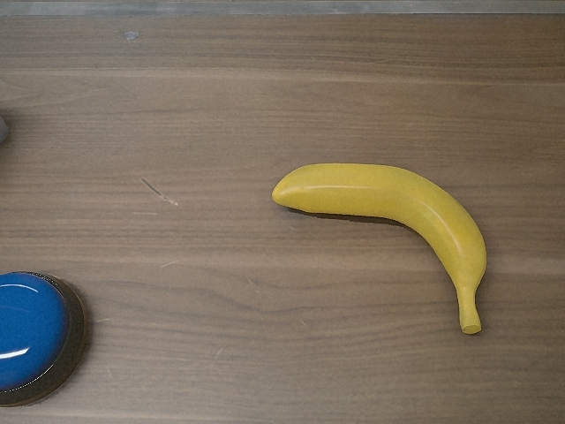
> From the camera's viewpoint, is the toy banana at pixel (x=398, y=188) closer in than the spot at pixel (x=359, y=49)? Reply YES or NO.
YES
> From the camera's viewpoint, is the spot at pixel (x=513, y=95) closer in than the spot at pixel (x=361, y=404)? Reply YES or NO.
NO
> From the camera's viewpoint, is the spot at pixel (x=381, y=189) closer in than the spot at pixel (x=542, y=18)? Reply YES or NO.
YES
